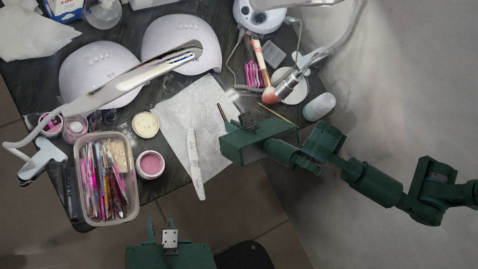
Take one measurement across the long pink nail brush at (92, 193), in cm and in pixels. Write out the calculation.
Physical size ≈ 8.7 cm
Endpoints: (89, 177), (96, 216)
Size in pixels = √((96 - 89)² + (216 - 177)²) = 40 px
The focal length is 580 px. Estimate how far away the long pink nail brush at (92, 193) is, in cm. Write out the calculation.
Distance from the camera = focal length · physical size / size in pixels = 580 · 8.7 / 40 = 126.2 cm
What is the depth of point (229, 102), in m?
1.426
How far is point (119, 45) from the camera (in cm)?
132.7
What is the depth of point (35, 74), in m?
1.291
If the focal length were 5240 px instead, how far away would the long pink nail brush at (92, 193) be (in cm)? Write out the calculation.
Distance from the camera = focal length · physical size / size in pixels = 5240 · 8.7 / 40 = 1139.7 cm
